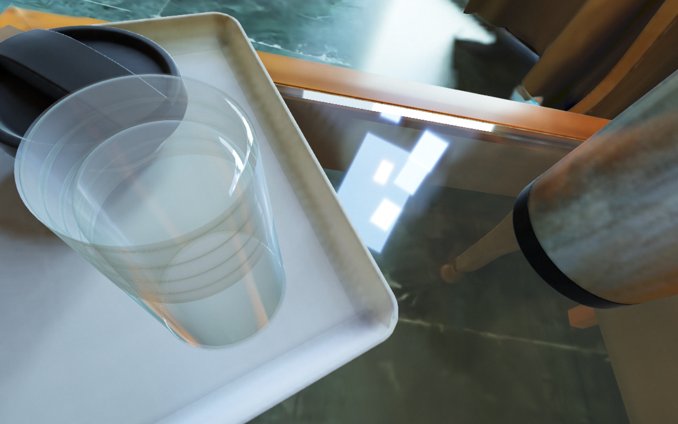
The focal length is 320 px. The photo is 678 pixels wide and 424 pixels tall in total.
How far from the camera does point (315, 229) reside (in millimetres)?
206

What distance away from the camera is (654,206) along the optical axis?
0.148 m

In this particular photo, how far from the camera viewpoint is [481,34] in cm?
106.7

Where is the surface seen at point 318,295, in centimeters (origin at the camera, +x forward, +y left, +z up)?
(18.7, 1.2, -4.9)

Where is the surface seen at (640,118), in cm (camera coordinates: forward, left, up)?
(15.6, -15.2, 4.7)

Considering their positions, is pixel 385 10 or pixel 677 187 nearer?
pixel 677 187

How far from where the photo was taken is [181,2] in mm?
880

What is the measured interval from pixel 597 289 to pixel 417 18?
3.592ft

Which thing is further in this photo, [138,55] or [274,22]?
[274,22]

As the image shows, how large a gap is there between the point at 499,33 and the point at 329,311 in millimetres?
1263

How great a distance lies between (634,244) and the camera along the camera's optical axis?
0.531 feet

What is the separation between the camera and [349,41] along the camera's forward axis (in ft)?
3.037

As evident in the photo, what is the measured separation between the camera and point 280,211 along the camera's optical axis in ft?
0.685

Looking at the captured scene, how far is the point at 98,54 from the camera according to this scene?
17.3cm

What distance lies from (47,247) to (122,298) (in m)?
0.052

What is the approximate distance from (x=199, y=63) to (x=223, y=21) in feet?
0.137

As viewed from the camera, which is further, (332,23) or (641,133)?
(332,23)
